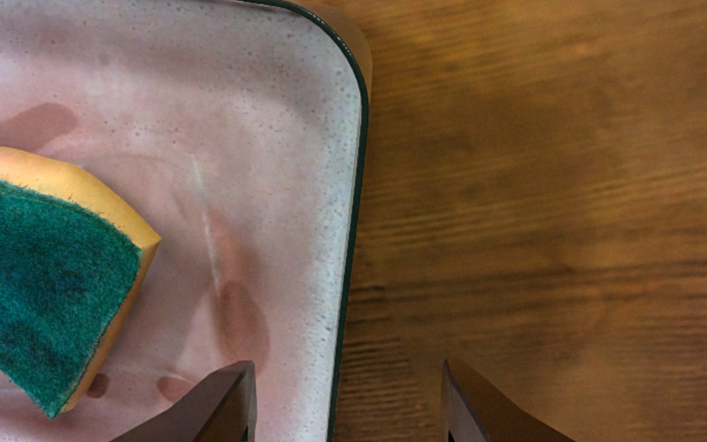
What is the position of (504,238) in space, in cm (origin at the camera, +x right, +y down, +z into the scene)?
(4.5, 0.5, 24.5)

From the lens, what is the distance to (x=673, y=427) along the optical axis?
0.258 m

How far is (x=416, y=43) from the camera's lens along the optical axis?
8.99 inches

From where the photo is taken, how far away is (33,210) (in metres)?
0.228

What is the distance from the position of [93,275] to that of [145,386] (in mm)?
52

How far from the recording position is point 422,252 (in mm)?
252

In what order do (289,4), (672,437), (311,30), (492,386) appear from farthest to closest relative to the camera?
(672,437), (311,30), (289,4), (492,386)

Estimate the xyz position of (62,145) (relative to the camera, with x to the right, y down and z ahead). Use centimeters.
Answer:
(-8.5, -2.2, 24.1)

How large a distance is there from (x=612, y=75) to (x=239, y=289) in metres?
0.122

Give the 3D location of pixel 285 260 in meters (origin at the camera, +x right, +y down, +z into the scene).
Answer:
(-0.020, 0.011, 0.237)

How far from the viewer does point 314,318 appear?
9.51 inches

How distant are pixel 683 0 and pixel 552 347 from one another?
10.9cm

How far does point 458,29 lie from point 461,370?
11.1cm

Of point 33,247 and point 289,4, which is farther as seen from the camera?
point 33,247

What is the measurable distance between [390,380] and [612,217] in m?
0.090

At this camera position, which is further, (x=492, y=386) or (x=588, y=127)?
(x=588, y=127)

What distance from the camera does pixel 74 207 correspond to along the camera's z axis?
0.752ft

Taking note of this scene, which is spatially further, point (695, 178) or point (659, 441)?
point (659, 441)

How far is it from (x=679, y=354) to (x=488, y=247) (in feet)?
0.219

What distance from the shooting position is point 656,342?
24.8 cm

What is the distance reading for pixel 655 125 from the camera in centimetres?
22.4

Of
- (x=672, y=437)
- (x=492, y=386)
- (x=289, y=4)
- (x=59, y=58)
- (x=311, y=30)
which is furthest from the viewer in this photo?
(x=672, y=437)

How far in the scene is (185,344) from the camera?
25.8 cm
